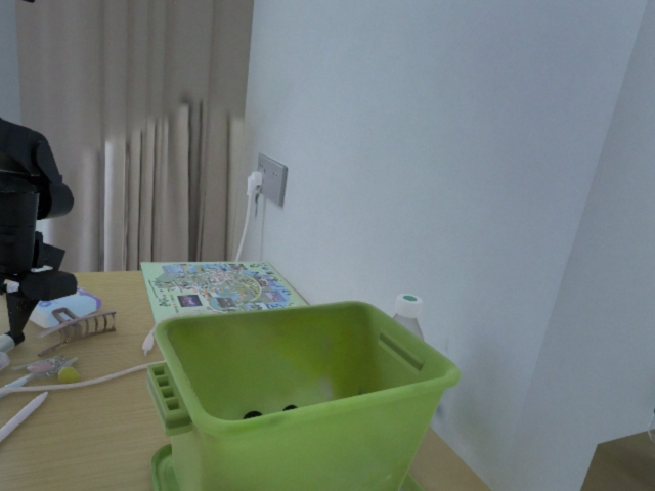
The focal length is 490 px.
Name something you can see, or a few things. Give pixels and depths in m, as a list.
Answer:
- brown hair clip [66,328]: 0.722 m
- pink charging cable [74,386]: 0.623 m
- pale pink pen [30,409]: 0.562 m
- green bin [383,400]: 0.421 m

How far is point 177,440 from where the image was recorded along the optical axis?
1.518 ft

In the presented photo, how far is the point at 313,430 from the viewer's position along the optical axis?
1.322 ft

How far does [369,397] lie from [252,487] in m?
0.121

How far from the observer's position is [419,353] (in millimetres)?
524

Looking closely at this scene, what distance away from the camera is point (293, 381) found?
0.582 metres

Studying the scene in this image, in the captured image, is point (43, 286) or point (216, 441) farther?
point (43, 286)

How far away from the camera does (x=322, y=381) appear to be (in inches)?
23.81

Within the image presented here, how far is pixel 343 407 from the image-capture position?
0.399 meters

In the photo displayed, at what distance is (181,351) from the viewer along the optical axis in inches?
19.62

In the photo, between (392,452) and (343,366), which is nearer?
(392,452)

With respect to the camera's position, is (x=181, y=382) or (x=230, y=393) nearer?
(x=181, y=382)

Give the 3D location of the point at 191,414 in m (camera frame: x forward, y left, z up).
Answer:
(0.359, 0.101, -0.126)

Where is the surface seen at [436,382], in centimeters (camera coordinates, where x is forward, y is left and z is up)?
(45.4, -9.9, -12.5)

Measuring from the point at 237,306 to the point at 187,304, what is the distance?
0.305 ft

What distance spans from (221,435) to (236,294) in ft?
2.091

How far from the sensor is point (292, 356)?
57.3 cm

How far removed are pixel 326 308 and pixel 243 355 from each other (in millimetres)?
113
